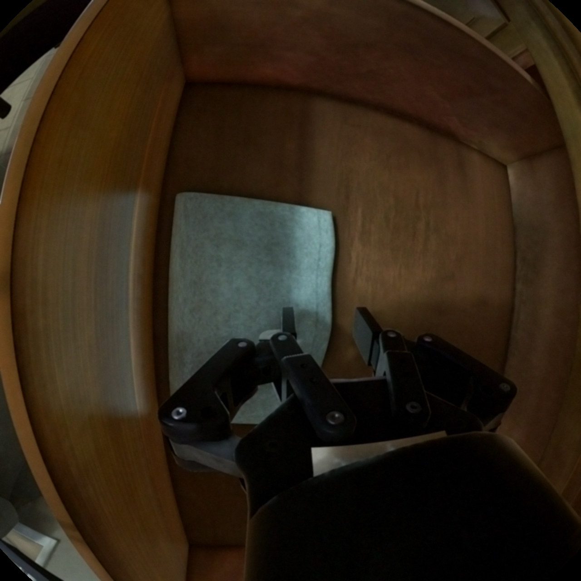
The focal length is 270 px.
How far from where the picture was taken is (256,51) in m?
0.138

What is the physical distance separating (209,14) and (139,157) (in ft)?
0.351

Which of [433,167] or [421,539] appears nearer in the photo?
[421,539]

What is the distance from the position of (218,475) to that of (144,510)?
0.292 ft

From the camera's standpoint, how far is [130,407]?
0.414ft

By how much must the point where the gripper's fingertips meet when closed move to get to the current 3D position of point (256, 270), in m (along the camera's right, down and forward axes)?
(-0.044, -0.033, 0.008)

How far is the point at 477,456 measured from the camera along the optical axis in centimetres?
3.1

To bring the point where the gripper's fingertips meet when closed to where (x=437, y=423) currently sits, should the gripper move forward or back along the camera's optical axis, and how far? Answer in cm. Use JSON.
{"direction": "back", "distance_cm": 10.1}

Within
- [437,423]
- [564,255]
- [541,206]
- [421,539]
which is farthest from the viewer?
[541,206]

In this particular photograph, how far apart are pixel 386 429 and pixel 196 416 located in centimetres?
5.8

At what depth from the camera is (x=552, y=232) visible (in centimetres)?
18.7

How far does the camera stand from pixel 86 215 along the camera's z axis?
80mm

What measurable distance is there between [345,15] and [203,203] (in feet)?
0.526

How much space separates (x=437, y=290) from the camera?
0.221 metres

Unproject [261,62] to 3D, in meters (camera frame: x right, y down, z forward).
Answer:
(-0.022, -0.174, 0.152)

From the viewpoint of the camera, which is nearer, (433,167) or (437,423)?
(437,423)

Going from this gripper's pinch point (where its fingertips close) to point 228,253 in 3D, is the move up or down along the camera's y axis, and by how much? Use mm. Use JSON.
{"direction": "up", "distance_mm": 44}

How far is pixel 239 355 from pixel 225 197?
0.376ft

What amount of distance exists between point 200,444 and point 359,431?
0.049 meters

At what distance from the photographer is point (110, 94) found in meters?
0.074

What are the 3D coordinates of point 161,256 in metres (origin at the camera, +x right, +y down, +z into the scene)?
(-0.092, -0.024, 0.176)

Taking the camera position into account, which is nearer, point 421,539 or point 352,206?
point 421,539

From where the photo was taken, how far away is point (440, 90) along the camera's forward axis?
0.153 meters

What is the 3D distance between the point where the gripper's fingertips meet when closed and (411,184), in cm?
15.0

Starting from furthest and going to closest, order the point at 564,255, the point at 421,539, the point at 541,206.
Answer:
1. the point at 541,206
2. the point at 564,255
3. the point at 421,539

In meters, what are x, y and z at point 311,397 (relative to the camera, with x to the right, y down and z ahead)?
(0.007, 0.033, 0.078)

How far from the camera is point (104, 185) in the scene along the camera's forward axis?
9.1 cm
